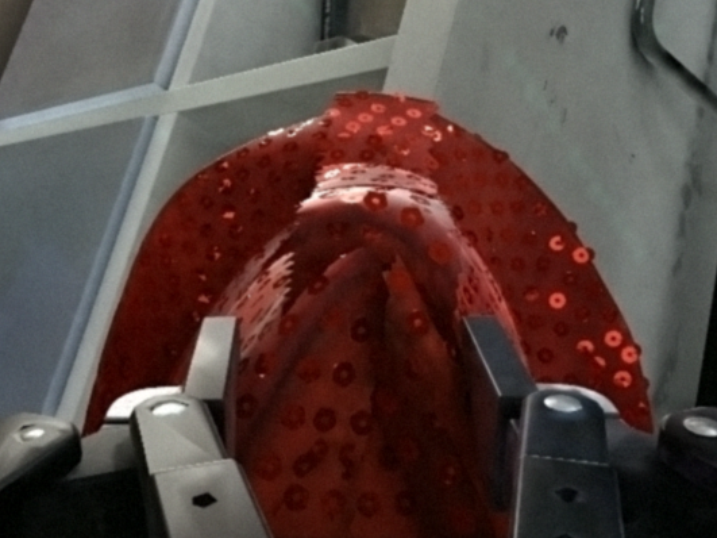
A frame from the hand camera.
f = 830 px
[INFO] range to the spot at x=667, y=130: 561 mm
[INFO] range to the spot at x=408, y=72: 384 mm
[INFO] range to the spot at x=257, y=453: 149 mm
